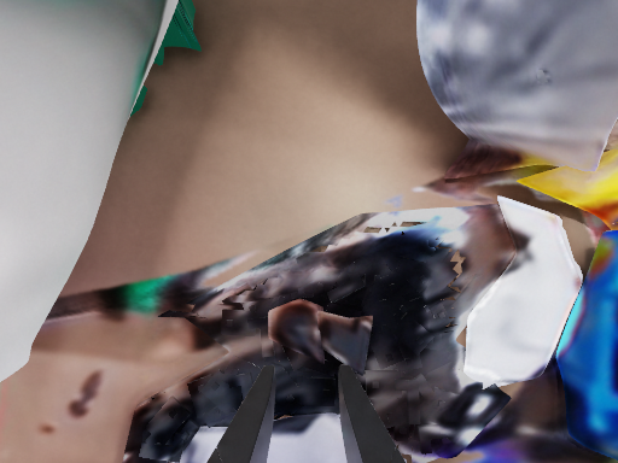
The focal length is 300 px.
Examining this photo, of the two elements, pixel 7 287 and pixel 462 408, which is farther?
pixel 462 408

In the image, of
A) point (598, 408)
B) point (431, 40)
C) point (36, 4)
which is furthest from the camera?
point (598, 408)

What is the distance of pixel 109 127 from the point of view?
0.12m

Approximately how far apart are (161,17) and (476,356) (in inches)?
8.91

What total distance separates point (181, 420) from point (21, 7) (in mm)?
172

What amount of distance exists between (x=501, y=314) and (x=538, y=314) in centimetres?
1.6

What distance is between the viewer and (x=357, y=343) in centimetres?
15.3

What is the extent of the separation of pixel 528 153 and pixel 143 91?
0.22m

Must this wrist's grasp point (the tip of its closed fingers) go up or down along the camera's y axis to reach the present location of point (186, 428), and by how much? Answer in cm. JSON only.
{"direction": "down", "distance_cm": 4.2}

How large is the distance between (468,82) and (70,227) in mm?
165

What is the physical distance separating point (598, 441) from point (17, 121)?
10.37 inches

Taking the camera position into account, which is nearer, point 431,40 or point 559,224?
point 431,40

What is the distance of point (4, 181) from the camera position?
0.298ft

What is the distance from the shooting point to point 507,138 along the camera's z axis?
0.471 ft

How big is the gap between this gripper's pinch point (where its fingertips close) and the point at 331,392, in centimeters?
4.3

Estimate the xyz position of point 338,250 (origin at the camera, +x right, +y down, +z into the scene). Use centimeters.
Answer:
(1.6, 1.0, 16.3)

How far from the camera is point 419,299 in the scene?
0.16 metres

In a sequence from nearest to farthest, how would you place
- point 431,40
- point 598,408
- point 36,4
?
1. point 36,4
2. point 431,40
3. point 598,408

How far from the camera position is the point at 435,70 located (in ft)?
0.40

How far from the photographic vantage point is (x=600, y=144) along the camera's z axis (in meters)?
0.12

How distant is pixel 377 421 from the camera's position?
93mm

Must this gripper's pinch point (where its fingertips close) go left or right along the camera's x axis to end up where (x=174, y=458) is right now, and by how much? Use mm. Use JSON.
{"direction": "left", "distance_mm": 65}

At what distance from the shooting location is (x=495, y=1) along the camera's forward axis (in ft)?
0.32

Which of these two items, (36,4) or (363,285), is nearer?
(36,4)

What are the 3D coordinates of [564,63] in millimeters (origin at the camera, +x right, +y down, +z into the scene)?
(88, -58, 104)

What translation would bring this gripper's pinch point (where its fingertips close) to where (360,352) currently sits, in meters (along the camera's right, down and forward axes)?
(0.027, 0.005, 0.032)

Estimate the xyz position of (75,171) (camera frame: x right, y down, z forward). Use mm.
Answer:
(-87, -22, 112)
